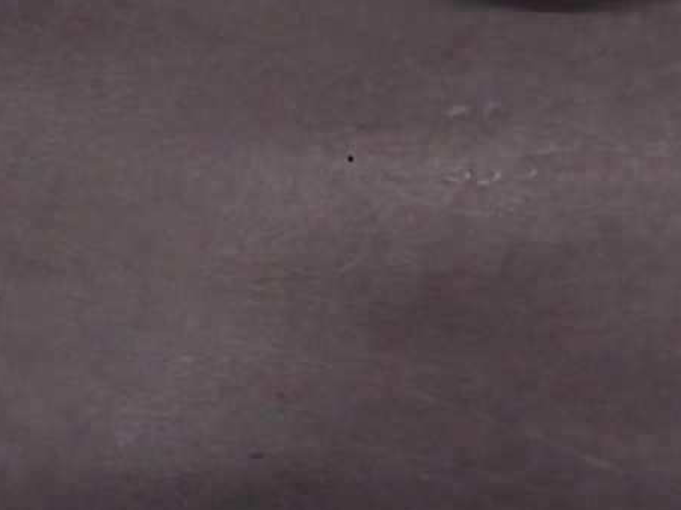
The distance between the lens and the spot at (565, 358) is 1.49 m.
In this image, the depth of the spot at (260, 142) is roughly 1.62 m.
From where the picture was taken, the spot at (402, 82) is about 1.65 m away.
From where the picture was taken, the spot at (591, 497) is about 1.42 m away.
